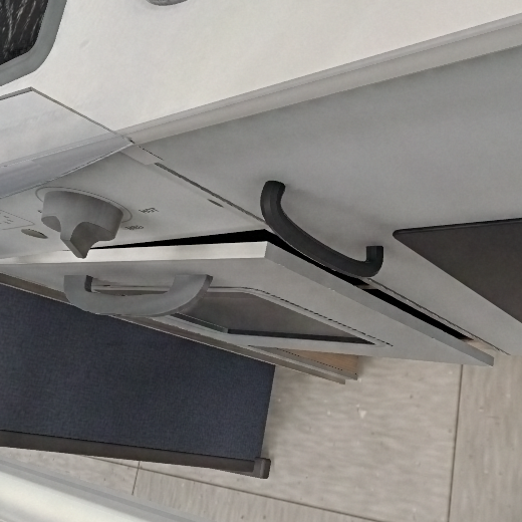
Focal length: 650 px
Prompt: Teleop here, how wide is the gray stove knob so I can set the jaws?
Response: 2.6 centimetres.

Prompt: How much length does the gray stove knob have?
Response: 3.9 centimetres.

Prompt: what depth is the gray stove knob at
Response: 32.4 centimetres.

